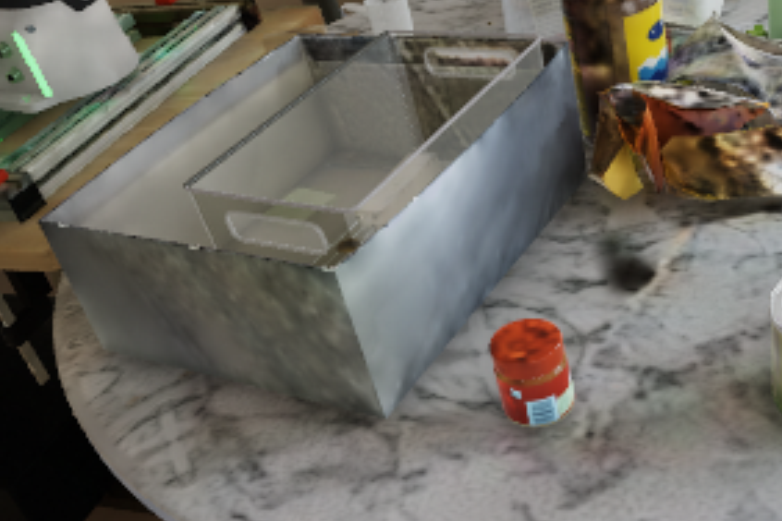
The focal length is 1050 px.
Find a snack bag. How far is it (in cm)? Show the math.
Position in the image: (666, 131)
Edge pixels: (716, 199), (719, 91)
Span in the image = √((719 - 716)² + (199 - 91)²) = 108 px
True span ≈ 8.2 cm
Distance from the camera = focal length × true span / span in the image = 1050 × 8.2 / 108 = 79.7 cm
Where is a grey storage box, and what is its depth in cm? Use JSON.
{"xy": [447, 272], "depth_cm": 69.9}
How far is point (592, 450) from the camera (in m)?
0.611
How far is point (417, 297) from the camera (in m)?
0.673
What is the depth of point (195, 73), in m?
1.311
